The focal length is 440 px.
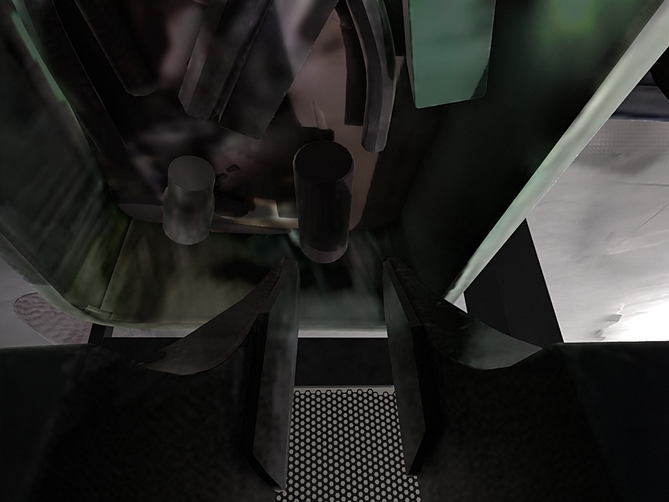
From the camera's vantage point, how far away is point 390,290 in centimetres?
12.2

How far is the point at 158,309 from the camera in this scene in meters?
0.160

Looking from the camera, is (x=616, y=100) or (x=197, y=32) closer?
(x=616, y=100)

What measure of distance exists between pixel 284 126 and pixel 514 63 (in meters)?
0.065

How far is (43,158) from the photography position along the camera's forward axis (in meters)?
0.116

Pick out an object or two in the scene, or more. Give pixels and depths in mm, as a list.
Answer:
- dark cylinder [334, 185]: 124 mm
- stepped cylinder [187, 194]: 130 mm

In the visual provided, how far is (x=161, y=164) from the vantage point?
14.4 centimetres

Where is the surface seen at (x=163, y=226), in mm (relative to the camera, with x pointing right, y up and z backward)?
(-58, 8, -149)

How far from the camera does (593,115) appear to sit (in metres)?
0.081

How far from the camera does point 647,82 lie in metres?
0.149

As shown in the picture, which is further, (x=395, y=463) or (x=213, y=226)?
(x=395, y=463)

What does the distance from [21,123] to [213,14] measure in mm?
56

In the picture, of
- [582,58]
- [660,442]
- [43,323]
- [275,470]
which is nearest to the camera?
[660,442]

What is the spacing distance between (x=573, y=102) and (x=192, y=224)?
0.360ft

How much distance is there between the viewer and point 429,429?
0.262 feet

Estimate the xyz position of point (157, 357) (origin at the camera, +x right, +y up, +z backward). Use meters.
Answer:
(-0.030, -0.018, -0.074)

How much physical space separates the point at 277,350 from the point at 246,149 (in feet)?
0.219

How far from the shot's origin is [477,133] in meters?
0.112
